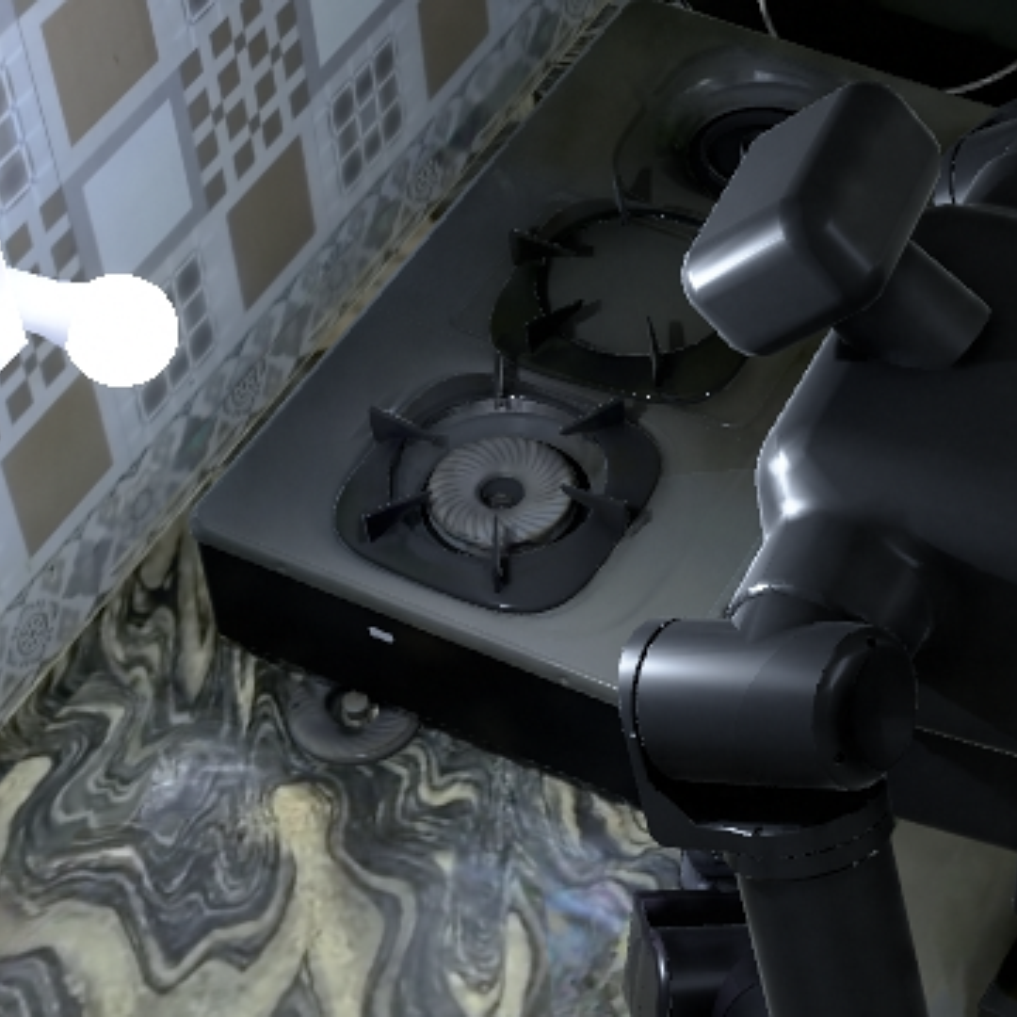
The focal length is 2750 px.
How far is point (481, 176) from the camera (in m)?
2.344
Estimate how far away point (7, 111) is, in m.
1.890
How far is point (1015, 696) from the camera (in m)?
1.518
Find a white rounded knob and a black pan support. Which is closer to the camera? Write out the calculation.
White rounded knob: at (105, 331), depth ≈ 142.9 cm
Black pan support: at (408, 557), depth ≈ 204.7 cm
Compare the depths: 142.9 < 204.7
Closer to the camera: white rounded knob
